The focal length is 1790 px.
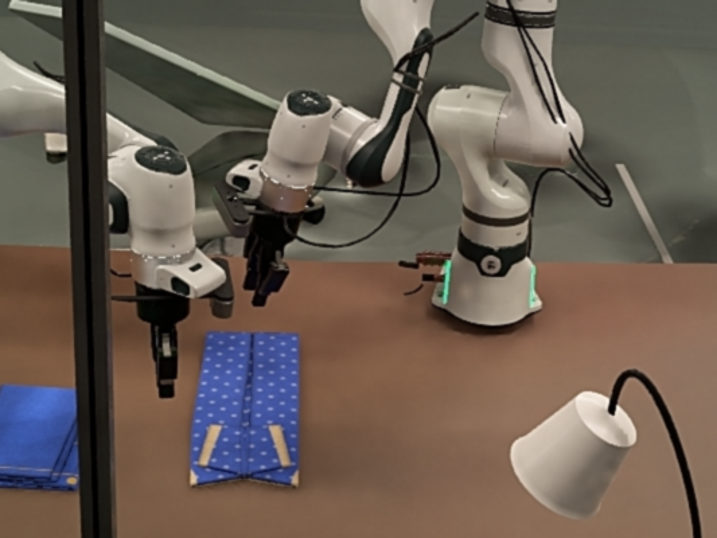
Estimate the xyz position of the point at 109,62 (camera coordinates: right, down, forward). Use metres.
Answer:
(-0.530, -0.440, 3.807)

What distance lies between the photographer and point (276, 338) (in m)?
2.958

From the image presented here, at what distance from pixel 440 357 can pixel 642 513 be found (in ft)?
1.634

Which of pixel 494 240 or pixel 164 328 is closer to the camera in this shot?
pixel 164 328

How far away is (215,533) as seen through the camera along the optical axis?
250.3cm

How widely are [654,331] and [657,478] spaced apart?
439mm

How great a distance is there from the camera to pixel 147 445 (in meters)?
2.684

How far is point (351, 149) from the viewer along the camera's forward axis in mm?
2727

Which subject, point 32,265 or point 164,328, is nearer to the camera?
point 164,328

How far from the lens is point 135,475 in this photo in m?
2.616

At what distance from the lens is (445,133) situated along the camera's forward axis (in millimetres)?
2888

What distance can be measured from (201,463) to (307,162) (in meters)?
0.479

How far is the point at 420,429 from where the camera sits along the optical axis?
2755mm

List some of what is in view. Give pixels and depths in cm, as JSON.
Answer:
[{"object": "chair", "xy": [171, 82], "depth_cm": 390.9}, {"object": "white desk lamp", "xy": [560, 462], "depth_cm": 214.6}]

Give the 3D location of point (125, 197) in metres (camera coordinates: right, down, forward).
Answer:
(-0.309, -0.096, 2.377)

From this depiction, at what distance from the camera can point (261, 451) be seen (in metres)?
2.661

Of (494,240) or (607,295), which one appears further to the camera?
(607,295)

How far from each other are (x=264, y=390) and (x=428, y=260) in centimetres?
42.6
